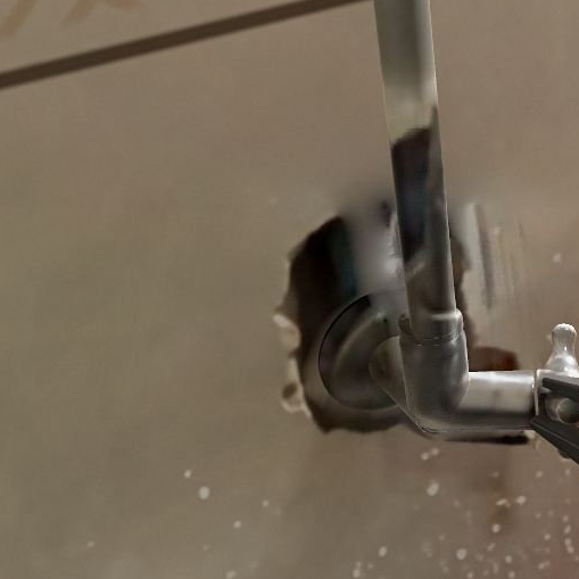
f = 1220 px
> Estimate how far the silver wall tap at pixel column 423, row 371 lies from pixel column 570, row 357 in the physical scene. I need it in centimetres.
~5.5cm
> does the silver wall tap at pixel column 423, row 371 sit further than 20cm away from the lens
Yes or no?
yes
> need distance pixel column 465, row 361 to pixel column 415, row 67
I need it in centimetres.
~11.1cm
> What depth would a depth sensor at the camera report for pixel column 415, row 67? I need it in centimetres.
~34.9cm
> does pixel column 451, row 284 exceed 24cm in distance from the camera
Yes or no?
yes
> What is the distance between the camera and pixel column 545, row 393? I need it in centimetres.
~41.1cm
